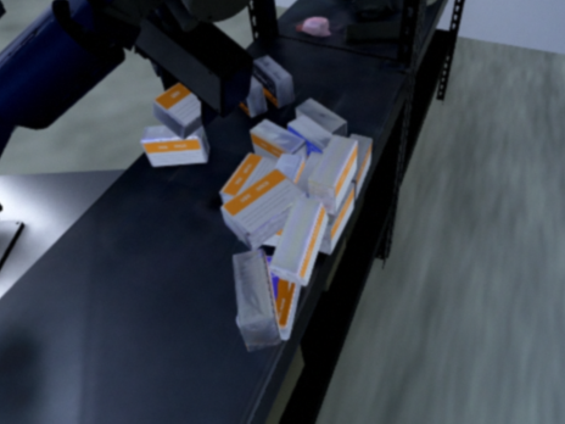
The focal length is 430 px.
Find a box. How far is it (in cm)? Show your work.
Location: (291, 247)
Edge pixels: (286, 280), (312, 199)
Size in pixels = sqrt((312 - 286)^2 + (280 - 199)^2) = 85 px
Actual size: about 9.1 cm
Distance = focal length * actual size / size in pixels = 430 * 9.1 / 85 = 46.0 cm
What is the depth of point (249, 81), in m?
0.476
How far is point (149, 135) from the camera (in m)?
0.639
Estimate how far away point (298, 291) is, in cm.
51.4
